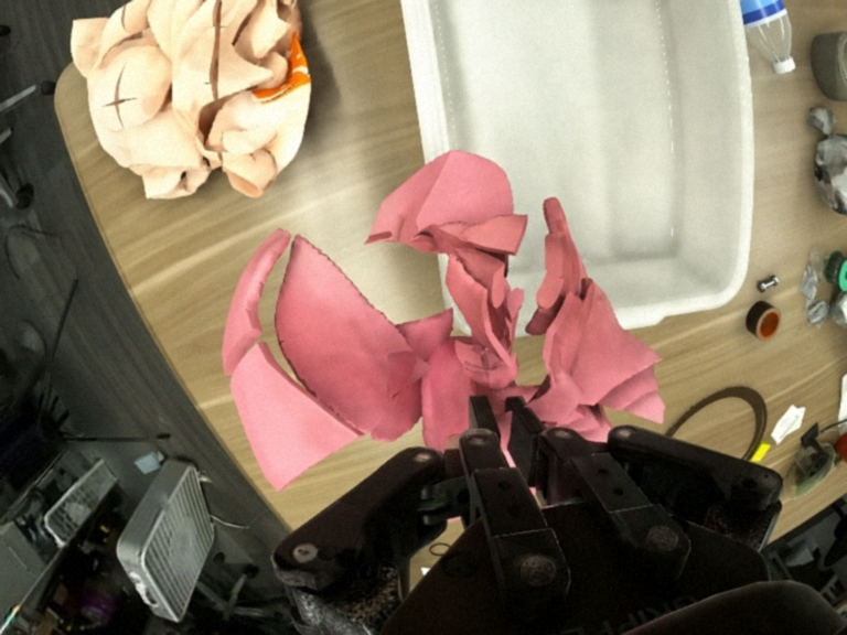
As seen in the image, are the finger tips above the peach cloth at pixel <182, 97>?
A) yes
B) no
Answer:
B
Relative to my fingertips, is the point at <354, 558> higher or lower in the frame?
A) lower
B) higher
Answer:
A
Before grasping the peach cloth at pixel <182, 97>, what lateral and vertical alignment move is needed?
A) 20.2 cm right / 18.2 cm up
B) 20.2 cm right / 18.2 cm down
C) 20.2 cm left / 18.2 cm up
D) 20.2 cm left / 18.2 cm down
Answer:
C
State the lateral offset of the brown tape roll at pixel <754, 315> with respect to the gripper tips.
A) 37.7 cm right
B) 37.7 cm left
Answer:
A
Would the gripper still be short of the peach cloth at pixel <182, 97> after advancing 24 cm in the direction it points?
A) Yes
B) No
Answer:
B
